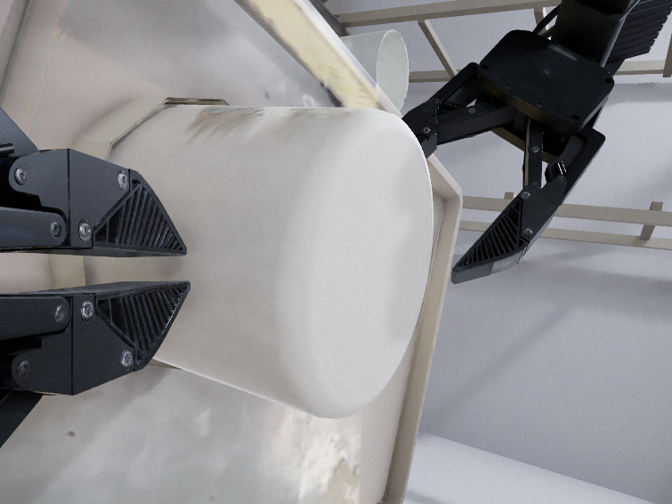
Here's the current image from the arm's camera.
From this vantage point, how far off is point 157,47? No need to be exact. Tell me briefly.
28 centimeters.

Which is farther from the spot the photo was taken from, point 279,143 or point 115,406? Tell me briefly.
Looks like point 115,406.

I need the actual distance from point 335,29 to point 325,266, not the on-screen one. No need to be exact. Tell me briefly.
Looks like 143 centimeters.

